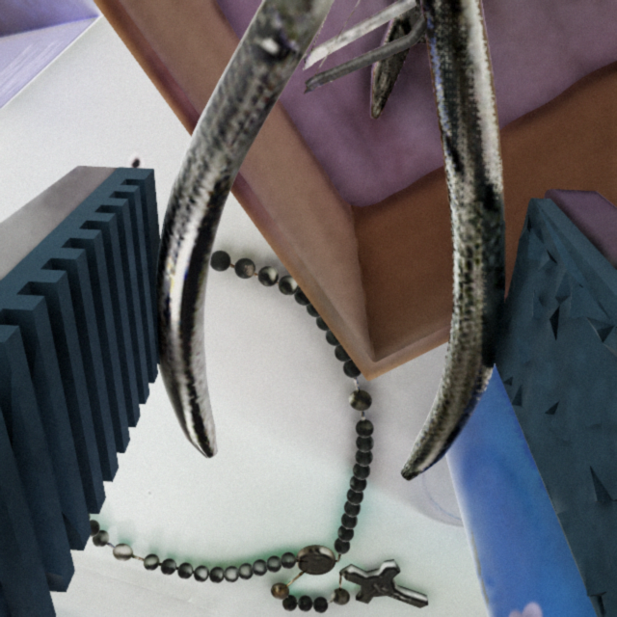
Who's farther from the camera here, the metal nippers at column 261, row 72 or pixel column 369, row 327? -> Pixel column 369, row 327.
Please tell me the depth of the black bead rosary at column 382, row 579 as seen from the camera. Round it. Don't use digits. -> Twelve inches.
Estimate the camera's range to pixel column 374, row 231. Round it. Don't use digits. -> Six inches.
